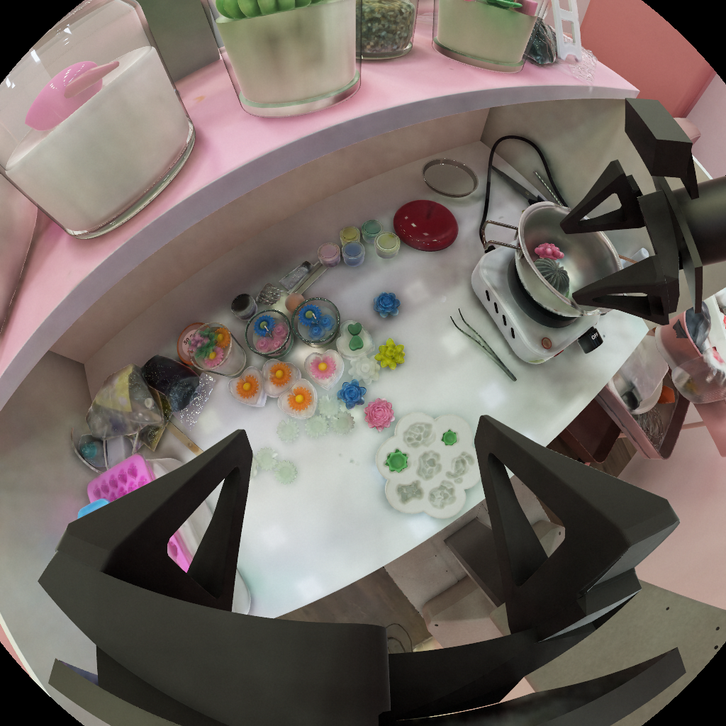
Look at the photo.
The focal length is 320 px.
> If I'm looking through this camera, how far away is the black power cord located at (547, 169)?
Approximately 39.8 cm.
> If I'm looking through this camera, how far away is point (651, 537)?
Approximately 3.5 cm.
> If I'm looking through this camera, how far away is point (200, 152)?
Approximately 12.6 cm.
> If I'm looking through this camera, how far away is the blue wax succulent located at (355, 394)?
Approximately 35.9 cm.
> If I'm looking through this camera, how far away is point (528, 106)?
Approximately 34.6 cm.
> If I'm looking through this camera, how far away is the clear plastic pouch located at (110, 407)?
Approximately 32.3 cm.
